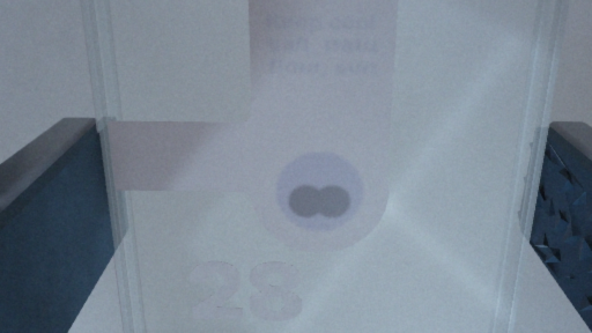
[request] What's the distance from my viewpoint to the spot at 34,313?
[reply] 0.065 meters
[request] If you measured straight from the spot at 579,184 to the spot at 8,323 with a ruler, what would you get?
[reply] 0.070 meters
[request] Give the depth of the spot at 45,331 relative to the camera.
[reply] 0.068 meters
[request] whats closer to the camera the spot at 585,133 or the spot at 8,323
[reply] the spot at 8,323
[request] What's the distance from my viewpoint to the spot at 110,145?
[reply] 0.087 meters
